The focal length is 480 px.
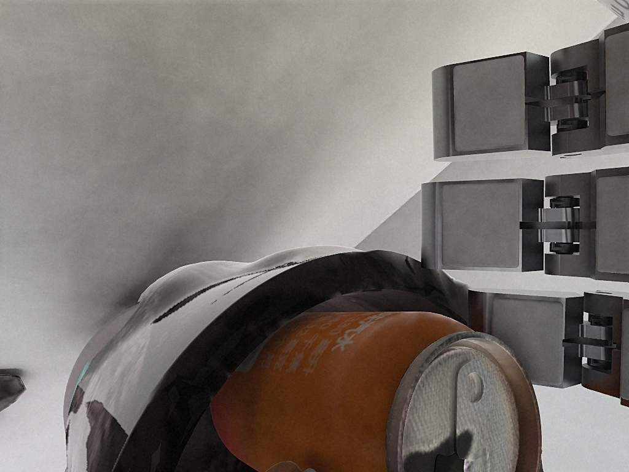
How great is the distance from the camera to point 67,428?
0.872ft

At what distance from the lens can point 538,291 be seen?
0.166m

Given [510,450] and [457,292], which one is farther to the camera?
[457,292]

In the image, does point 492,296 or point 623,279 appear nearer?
point 623,279

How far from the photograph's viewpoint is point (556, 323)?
0.148 meters

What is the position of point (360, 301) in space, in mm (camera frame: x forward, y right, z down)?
(235, 23, 32)

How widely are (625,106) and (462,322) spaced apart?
116 millimetres

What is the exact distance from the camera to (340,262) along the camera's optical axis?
7.06 inches

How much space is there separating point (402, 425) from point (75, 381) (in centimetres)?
27.5

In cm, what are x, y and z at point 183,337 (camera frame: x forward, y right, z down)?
(16.2, -4.5, 3.5)

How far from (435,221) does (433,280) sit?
0.053m

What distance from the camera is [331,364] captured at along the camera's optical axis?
0.132m

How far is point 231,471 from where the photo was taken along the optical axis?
386 mm

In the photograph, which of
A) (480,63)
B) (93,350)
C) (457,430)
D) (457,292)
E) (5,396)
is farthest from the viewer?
(5,396)

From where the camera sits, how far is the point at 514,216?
143mm

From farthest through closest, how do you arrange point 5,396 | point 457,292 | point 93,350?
1. point 5,396
2. point 93,350
3. point 457,292

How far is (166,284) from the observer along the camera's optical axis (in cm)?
26.6

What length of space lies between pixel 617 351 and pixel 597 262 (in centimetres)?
3.5

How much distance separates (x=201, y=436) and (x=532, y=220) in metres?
0.341

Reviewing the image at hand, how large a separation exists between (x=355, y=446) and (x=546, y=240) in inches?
3.41

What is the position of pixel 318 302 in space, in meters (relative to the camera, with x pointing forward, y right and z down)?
(0.170, 0.001, 0.024)

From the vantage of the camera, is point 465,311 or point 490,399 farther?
point 465,311

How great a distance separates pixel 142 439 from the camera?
13.5cm
